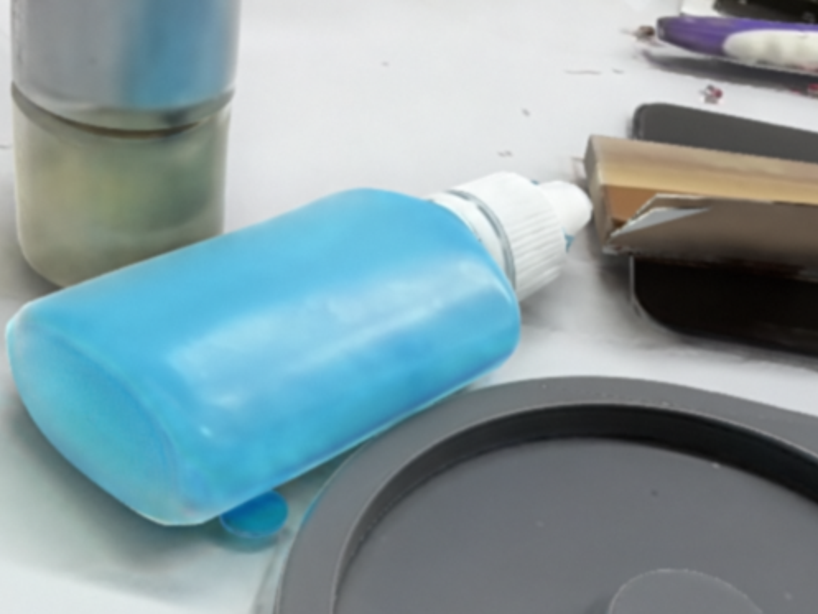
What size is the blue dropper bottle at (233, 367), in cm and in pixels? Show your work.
Actual size ≈ 5.7 cm
Opposite edges: (47, 437), (500, 268)
Size in the image = sqrt((500 - 47)^2 + (437 - 268)^2) = 483 px
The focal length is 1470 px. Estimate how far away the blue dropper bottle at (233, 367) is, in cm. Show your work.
Depth = focal length * actual size / size in the image = 1470 * 5.7 / 483 = 17.3 cm
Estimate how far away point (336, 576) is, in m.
0.15
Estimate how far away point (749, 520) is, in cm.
17.7
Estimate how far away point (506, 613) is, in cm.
15.7
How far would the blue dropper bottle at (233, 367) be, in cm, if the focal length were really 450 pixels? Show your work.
Depth = focal length * actual size / size in the image = 450 * 5.7 / 483 = 5.3 cm
